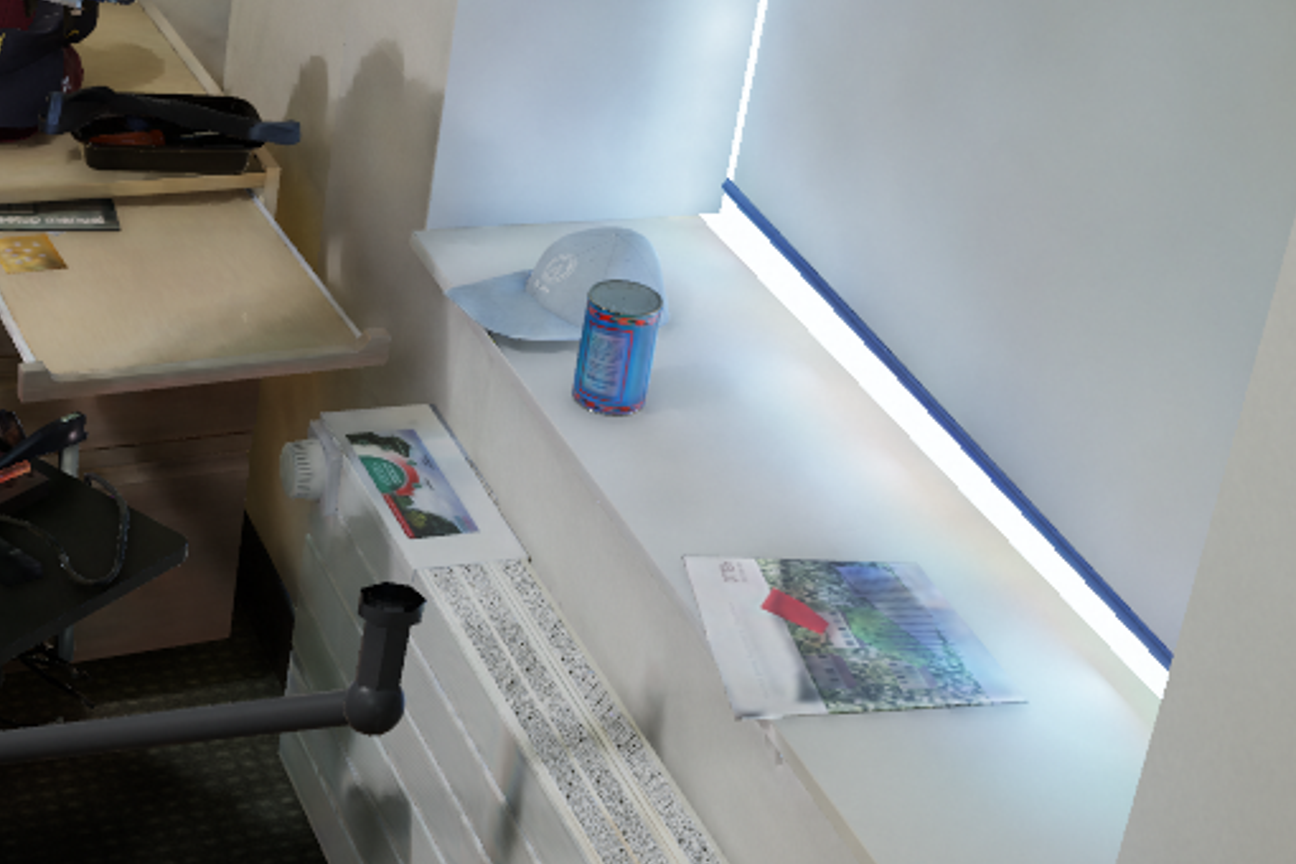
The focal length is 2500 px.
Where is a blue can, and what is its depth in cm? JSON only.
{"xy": [618, 344], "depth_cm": 242.0}
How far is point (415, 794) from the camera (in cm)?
245.7
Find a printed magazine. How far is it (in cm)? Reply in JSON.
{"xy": [855, 618], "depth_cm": 219.2}
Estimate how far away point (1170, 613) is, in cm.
214.7
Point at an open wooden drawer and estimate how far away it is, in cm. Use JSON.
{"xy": [85, 334], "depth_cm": 258.2}
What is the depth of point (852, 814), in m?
1.944
